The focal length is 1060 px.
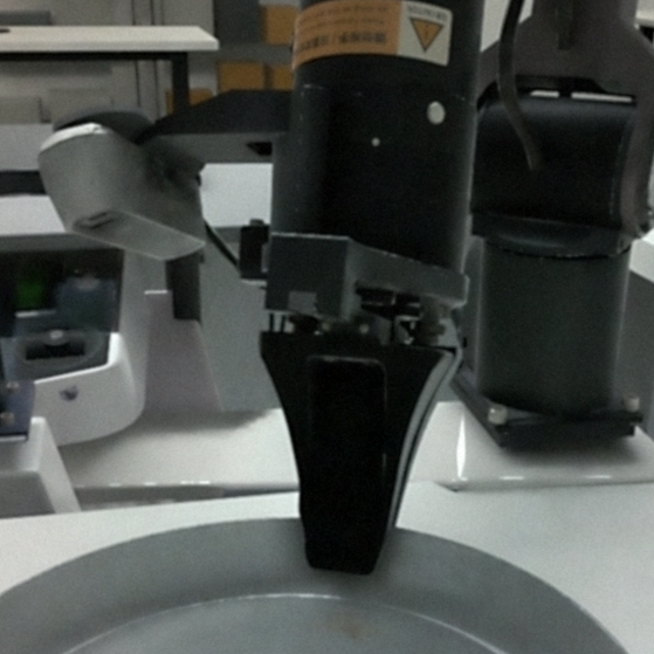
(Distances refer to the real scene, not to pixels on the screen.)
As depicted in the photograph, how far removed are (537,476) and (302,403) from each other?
225 mm

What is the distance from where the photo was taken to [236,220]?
2.416 ft

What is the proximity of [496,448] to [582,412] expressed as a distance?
46 millimetres

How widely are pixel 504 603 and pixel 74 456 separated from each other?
42.1 cm

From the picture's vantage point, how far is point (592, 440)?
541 millimetres

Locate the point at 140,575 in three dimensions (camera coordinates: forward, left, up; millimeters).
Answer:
(315, 56, -74)

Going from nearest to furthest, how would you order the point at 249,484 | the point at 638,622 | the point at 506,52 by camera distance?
the point at 638,622, the point at 506,52, the point at 249,484

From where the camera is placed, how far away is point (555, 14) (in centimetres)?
49.4

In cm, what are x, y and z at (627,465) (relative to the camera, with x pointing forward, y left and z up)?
(51.6, -14.8, -6.8)

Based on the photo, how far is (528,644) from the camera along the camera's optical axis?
287 mm

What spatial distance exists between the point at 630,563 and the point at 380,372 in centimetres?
18.5

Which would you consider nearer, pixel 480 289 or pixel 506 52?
pixel 506 52

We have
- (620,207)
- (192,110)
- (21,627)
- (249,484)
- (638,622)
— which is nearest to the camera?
(21,627)

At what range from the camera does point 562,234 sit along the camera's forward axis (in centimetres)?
49.5

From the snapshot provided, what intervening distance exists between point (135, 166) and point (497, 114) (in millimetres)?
243

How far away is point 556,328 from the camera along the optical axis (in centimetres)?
50.5

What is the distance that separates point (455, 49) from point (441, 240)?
5.4 cm

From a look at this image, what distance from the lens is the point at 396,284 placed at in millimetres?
281

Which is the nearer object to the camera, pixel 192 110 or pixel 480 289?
pixel 192 110

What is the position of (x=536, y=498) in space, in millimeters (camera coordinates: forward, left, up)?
(489, -98, -80)

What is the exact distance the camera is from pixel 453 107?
0.307 m

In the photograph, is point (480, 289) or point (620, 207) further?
point (480, 289)

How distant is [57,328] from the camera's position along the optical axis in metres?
0.704
